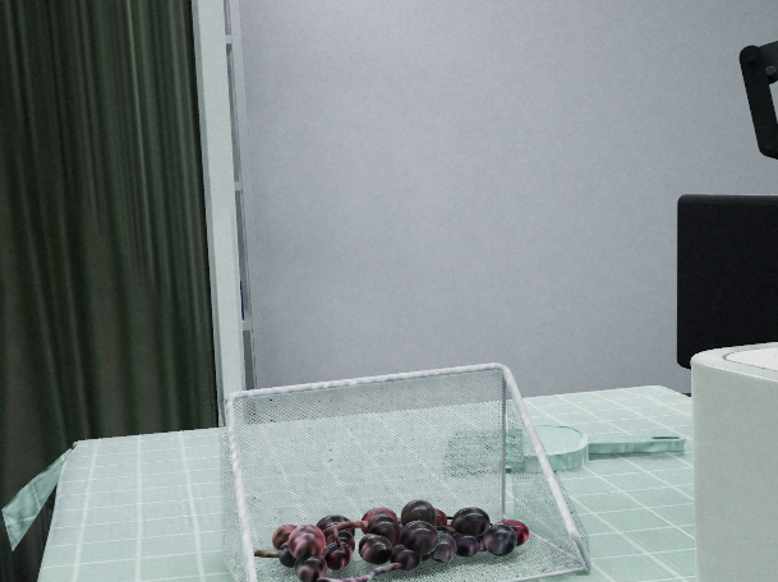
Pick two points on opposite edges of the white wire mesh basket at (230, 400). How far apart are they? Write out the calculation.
Real size ≈ 20.8 cm
Edge pixels: (221, 514), (549, 457)
Apparent size = √((549 − 221)² + (514 − 457)²) = 333 px
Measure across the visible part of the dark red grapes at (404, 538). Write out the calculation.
Real size ≈ 14.5 cm
Edge pixels: (280, 561), (511, 519)
Apparent size = √((511 − 280)² + (561 − 519)²) = 235 px
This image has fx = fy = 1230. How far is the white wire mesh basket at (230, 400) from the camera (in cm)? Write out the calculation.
Distance = focal length × real size ÷ apparent size = 1230 × 20.8 ÷ 333 = 76.8 cm
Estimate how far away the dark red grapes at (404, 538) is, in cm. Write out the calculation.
Distance = focal length × real size ÷ apparent size = 1230 × 14.5 ÷ 235 = 75.9 cm
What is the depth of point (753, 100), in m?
0.662
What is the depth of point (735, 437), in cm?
43.8
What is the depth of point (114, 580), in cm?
76.7
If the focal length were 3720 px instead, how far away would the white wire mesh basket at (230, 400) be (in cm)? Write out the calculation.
Distance = focal length × real size ÷ apparent size = 3720 × 20.8 ÷ 333 = 232.4 cm
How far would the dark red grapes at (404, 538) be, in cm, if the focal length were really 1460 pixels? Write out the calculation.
Distance = focal length × real size ÷ apparent size = 1460 × 14.5 ÷ 235 = 90.1 cm
